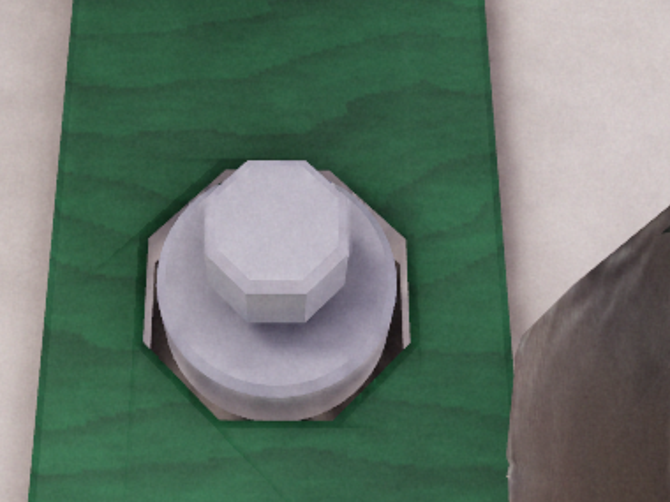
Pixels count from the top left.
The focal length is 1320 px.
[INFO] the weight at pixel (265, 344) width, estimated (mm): 27
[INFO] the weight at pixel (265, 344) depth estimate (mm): 139
